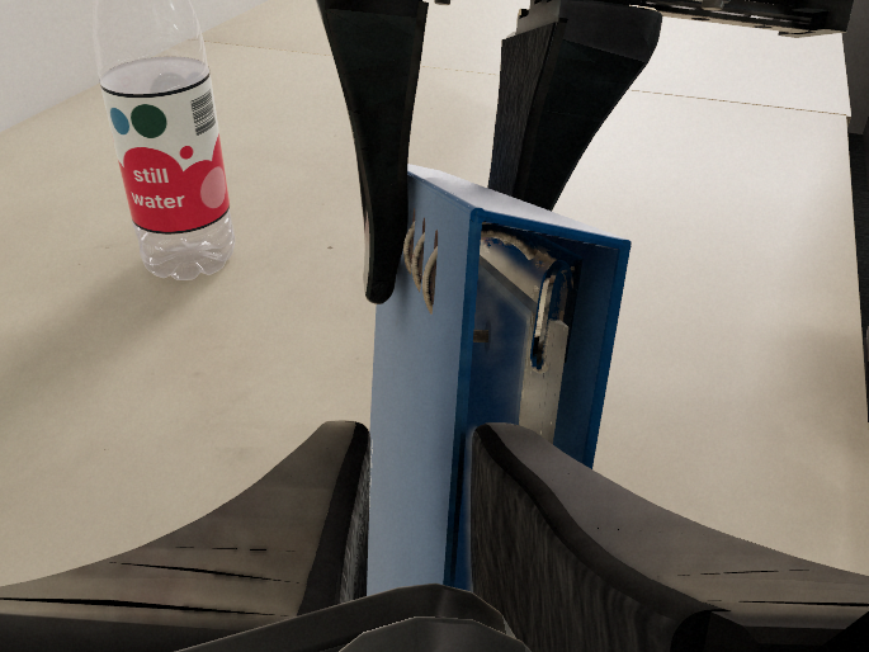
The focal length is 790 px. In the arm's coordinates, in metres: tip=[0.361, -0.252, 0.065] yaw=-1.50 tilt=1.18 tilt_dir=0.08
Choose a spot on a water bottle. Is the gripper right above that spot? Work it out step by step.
Water bottle: pixel (135, 43)
Going straight down, the gripper lands at: (421, 645)
Gap right in the image ≈ -0.136 m
Gap up in the image ≈ 0.345 m
Image right, in the arm's axes = (cos(yaw), sin(yaw)) = (cos(-1.50), sin(-1.50)) = (0.071, -0.997)
Image up, in the arm's axes = (-sin(yaw), cos(yaw)) = (0.997, 0.071)
Move = gap right × image right + gap up × image up = -0.136 × (0.071, -0.997) + 0.345 × (0.997, 0.071) = (0.334, 0.160) m
Target = tip + move = (0.361, -0.252) + (0.334, 0.160) = (0.695, -0.092) m
Length of the move = √(0.334² + 0.160²) = 0.370 m
Lined up (within 0.02 m)? 0.370 ≥ 0.02, so no
